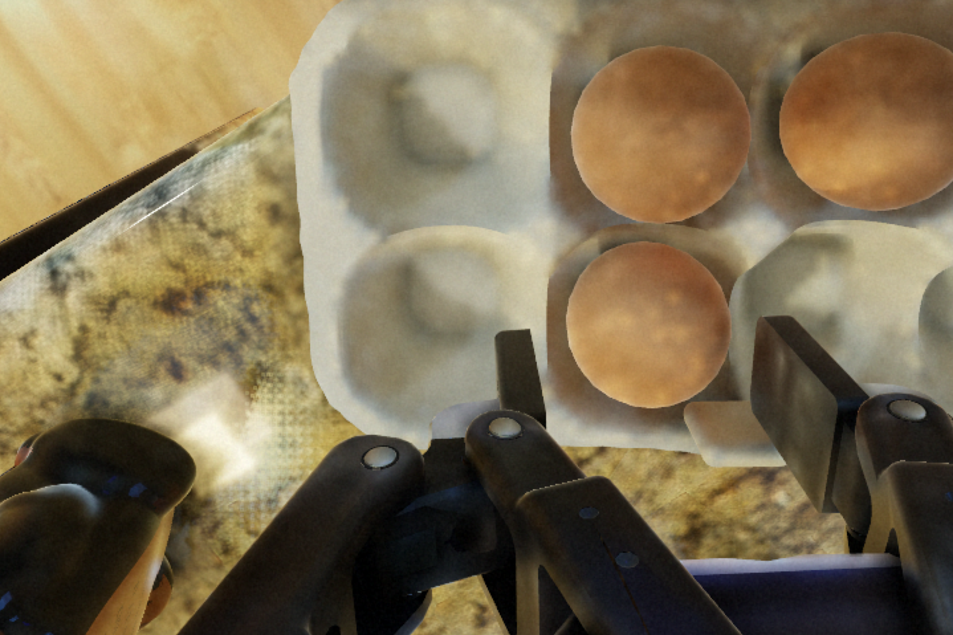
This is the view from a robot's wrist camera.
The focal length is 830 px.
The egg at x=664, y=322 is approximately 3.6 cm in width.
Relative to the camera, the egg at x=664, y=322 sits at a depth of 16.9 cm.
